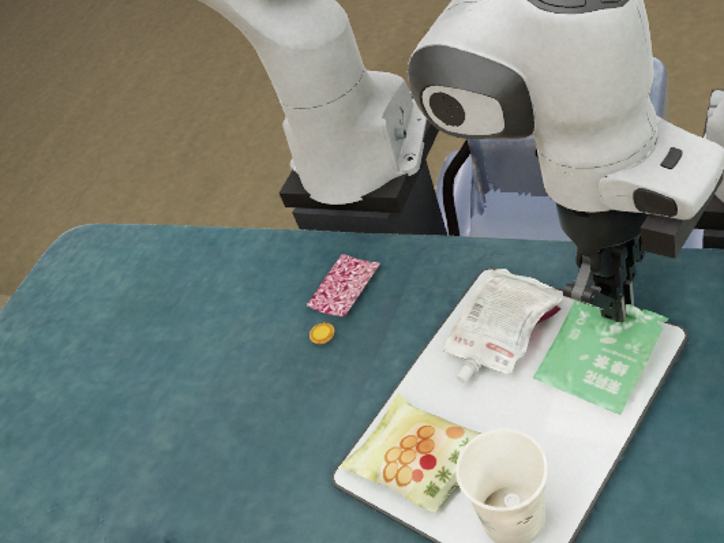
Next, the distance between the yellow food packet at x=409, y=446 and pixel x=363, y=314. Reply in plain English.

They're about 8.4in apart.

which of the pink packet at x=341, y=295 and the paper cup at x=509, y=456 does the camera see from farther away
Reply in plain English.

the pink packet

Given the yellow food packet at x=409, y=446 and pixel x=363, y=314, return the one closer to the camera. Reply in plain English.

the yellow food packet at x=409, y=446

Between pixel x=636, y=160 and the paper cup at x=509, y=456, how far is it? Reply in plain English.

I'd say 10.4in.

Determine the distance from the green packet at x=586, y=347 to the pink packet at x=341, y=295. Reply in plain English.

Approximately 11.6in.

